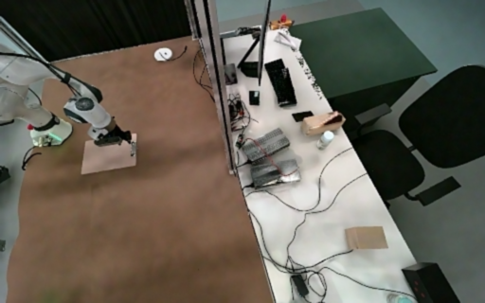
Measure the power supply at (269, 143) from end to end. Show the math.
Actual size ≈ 26.6 cm
Endpoints: (246, 155), (285, 136)
Size in pixels = √((285 − 246)² + (155 − 136)²) = 43 px
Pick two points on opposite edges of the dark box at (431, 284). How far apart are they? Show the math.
Actual size ≈ 15.1 cm
Endpoints: (414, 295), (445, 277)
Size in pixels = √((445 − 414)² + (295 − 277)²) = 36 px
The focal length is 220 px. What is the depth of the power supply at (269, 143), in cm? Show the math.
Distance = focal length × actual size / size in pixels = 220 × 26.6 / 43 = 136.1 cm
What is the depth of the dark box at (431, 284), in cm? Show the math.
Distance = focal length × actual size / size in pixels = 220 × 15.1 / 36 = 92.3 cm
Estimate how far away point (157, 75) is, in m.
1.585
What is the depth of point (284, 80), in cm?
150.5
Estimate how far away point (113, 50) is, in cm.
170.0
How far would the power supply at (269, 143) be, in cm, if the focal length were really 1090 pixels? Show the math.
Distance = focal length × actual size / size in pixels = 1090 × 26.6 / 43 = 674.3 cm
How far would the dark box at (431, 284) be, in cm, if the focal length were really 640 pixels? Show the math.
Distance = focal length × actual size / size in pixels = 640 × 15.1 / 36 = 268.4 cm
